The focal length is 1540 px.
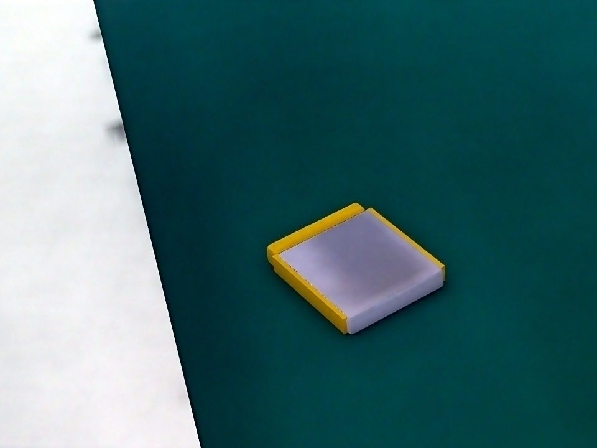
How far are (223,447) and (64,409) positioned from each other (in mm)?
29

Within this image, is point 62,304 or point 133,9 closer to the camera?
point 62,304

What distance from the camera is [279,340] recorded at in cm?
28.0

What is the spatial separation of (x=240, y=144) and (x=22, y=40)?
0.069 m

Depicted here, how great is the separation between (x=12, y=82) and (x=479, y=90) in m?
0.106

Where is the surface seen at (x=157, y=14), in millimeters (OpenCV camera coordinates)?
(-34, -51, 376)

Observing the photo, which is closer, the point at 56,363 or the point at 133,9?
the point at 56,363

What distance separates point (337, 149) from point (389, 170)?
14 millimetres

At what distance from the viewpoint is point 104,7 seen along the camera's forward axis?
1.251ft

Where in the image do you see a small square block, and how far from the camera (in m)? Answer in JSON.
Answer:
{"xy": [321, 256], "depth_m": 0.291}

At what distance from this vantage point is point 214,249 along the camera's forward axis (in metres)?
0.303

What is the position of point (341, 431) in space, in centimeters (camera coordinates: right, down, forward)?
(0.7, 3.5, 26.1)

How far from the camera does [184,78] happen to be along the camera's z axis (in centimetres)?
35.2

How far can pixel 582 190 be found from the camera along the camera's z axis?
308 mm

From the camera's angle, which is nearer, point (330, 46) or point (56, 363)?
point (56, 363)

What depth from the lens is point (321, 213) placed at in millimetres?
309

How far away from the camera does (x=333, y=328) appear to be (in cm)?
28.2

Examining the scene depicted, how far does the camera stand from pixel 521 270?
0.290m
